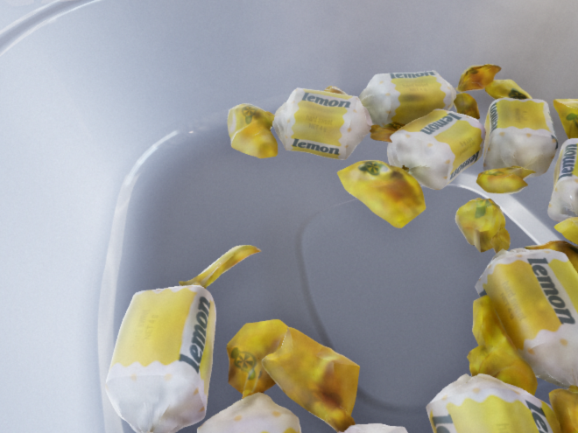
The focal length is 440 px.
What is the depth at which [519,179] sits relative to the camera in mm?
98

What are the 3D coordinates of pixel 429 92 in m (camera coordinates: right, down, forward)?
(0.038, -0.034, 0.119)

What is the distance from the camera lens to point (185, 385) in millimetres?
65

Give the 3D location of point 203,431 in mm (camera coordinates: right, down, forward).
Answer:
(-12, 30, 64)

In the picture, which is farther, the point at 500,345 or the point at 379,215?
the point at 379,215

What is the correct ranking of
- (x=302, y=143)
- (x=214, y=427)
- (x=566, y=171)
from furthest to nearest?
(x=302, y=143)
(x=566, y=171)
(x=214, y=427)

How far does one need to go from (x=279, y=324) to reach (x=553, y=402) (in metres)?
0.045

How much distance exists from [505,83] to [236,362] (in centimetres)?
11.0

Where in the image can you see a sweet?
(158, 327)

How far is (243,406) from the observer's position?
0.222 feet

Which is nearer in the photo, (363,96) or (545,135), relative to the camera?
(545,135)

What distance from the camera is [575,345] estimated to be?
0.228ft

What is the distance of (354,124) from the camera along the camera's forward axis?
0.371 feet

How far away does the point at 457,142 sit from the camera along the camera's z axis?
0.347 ft

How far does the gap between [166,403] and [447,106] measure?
0.330ft

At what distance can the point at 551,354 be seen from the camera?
2.75 inches

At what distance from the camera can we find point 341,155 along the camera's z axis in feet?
0.386

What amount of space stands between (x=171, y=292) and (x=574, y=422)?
63mm
